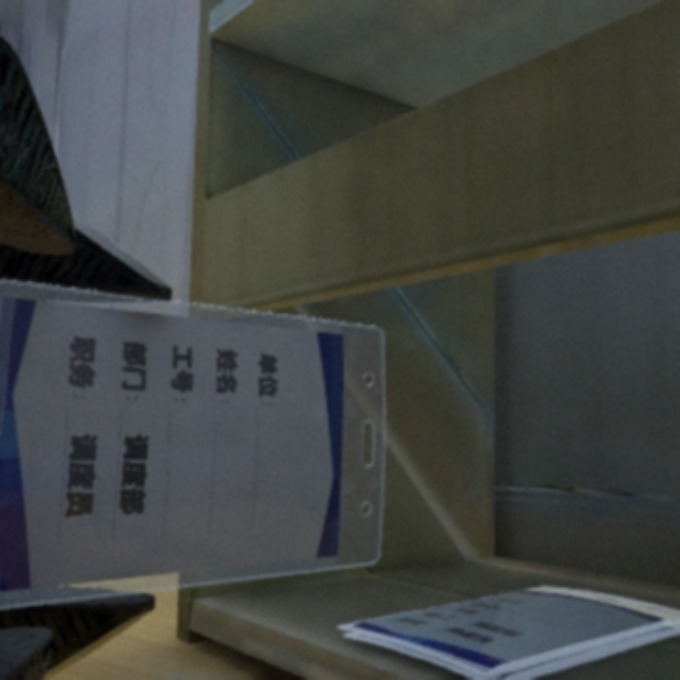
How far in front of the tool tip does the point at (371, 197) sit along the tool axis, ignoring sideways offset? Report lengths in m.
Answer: 0.07 metres.
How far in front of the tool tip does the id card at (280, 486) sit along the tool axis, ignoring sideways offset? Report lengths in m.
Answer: 0.04 metres.
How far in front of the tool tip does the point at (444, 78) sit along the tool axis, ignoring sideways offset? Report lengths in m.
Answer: 0.21 metres.
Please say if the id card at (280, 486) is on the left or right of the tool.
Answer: Right.
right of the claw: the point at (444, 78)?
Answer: Yes.
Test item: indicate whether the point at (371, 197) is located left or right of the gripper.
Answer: Right.
